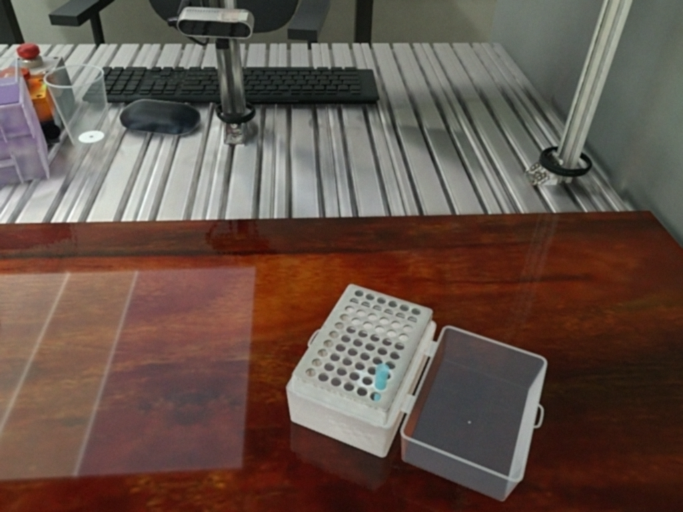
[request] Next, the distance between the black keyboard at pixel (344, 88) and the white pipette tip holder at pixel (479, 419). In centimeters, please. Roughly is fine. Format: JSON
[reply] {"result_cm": 61}
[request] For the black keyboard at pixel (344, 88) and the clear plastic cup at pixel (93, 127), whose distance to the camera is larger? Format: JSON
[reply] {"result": "black keyboard"}
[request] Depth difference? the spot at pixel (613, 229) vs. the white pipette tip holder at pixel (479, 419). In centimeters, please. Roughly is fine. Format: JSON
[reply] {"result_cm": 21}
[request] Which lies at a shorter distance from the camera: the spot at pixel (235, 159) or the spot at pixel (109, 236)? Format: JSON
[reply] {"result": "spot at pixel (109, 236)"}
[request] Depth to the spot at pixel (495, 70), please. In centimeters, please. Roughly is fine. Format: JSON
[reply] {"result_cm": 104}
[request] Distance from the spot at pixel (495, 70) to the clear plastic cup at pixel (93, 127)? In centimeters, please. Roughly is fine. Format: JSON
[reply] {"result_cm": 69}
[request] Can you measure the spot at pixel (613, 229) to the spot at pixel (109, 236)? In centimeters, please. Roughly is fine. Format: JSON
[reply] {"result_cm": 58}
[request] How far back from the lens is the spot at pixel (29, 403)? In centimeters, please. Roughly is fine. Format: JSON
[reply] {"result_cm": 48}
